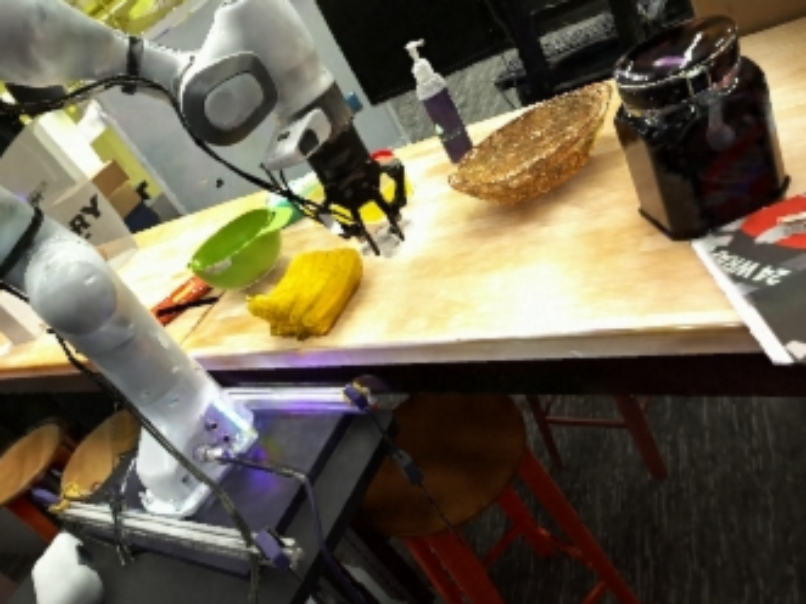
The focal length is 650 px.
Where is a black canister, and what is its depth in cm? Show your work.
Location: (700, 125)
Edge pixels: (669, 27), (725, 226)
Span in the image = √((725 − 669)² + (226 − 27)²) = 207 px
True span ≈ 20.2 cm
Depth = focal length × true span ÷ span in the image = 650 × 20.2 ÷ 207 = 63.4 cm
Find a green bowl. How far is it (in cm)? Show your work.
Location: (247, 259)
Edge pixels: (209, 284), (287, 207)
Span in the image = √((287 − 209)² + (284 − 207)²) = 110 px
True span ≈ 20.2 cm
Depth = focal length × true span ÷ span in the image = 650 × 20.2 ÷ 110 = 119.4 cm
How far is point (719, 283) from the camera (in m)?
0.613
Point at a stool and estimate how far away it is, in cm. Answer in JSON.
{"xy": [466, 485], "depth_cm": 104.8}
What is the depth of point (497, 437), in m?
1.085
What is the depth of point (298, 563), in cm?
80.6
